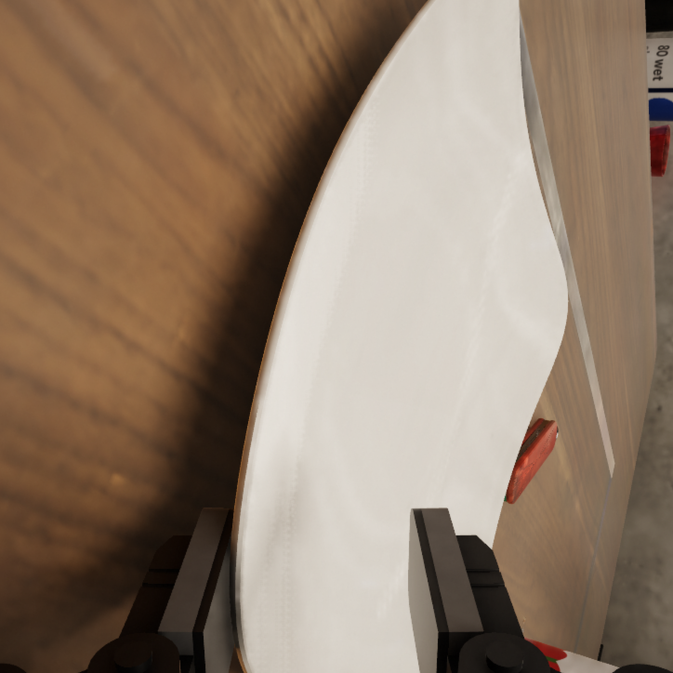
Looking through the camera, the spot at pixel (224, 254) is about 16 cm away.
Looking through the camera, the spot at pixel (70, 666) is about 14 cm away.
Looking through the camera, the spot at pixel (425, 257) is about 25 cm away.
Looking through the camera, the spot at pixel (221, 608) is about 13 cm away.
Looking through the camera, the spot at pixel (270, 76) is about 17 cm away.
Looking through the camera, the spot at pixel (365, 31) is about 20 cm away.
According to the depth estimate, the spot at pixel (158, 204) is 14 cm from the camera.
